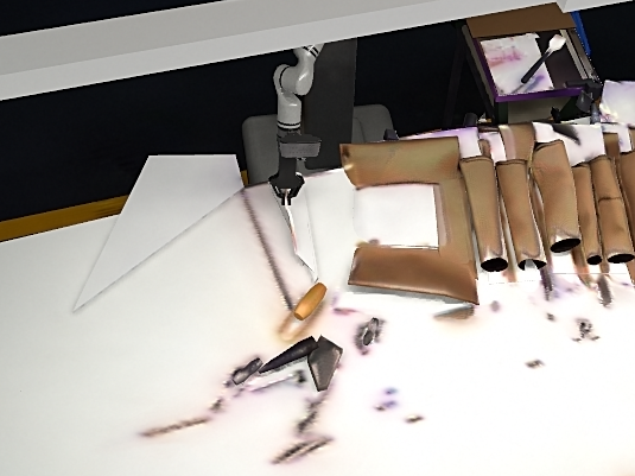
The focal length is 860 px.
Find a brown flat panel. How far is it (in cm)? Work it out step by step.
Location: (382, 261)
Opposite edges: (352, 260), (475, 280)
Span in the image = √((475 - 352)² + (280 - 260)²) = 125 px
Physical span ≈ 32.3 cm
Distance = focal length × physical span / span in the image = 860 × 32.3 / 125 = 222.2 cm
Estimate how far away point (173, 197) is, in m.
2.304
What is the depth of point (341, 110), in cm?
271.7
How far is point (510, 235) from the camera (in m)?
2.279
